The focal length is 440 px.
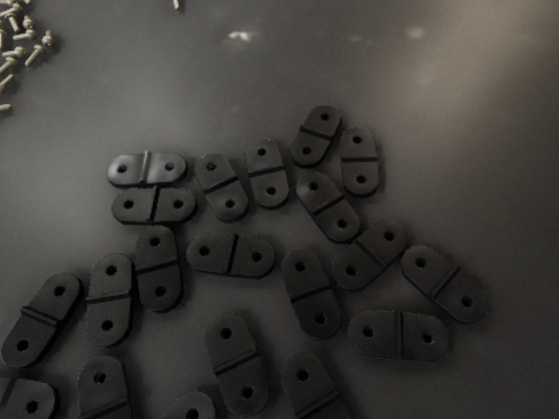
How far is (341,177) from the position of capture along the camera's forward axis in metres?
0.122

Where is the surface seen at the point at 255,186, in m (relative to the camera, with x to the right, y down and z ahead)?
(-0.006, -0.007, 0.119)

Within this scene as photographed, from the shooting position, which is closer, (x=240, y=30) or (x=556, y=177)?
(x=556, y=177)

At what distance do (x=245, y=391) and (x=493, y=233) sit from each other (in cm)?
7.1

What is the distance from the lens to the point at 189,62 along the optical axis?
14.7 centimetres

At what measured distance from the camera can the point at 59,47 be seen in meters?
0.156

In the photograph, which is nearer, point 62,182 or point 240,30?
point 62,182

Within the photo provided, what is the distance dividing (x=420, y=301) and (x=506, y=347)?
0.068ft

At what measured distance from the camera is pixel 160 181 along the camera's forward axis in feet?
0.402

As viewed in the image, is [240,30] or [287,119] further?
[240,30]

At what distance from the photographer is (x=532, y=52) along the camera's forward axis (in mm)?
137

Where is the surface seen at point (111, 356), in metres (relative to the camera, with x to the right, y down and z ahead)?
(-0.036, 0.032, 0.103)

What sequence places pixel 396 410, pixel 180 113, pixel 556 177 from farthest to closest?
pixel 180 113 > pixel 556 177 > pixel 396 410

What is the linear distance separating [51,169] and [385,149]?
0.096m

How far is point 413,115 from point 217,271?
0.073m

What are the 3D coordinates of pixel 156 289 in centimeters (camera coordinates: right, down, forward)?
(-2.9, 1.9, 10.9)

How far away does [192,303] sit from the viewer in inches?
4.31

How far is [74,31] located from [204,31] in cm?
4.7

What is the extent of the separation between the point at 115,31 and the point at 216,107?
5.4cm

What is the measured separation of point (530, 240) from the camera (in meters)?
0.108

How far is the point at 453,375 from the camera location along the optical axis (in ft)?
0.316

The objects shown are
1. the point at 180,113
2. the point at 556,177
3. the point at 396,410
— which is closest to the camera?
the point at 396,410

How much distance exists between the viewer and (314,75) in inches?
5.51
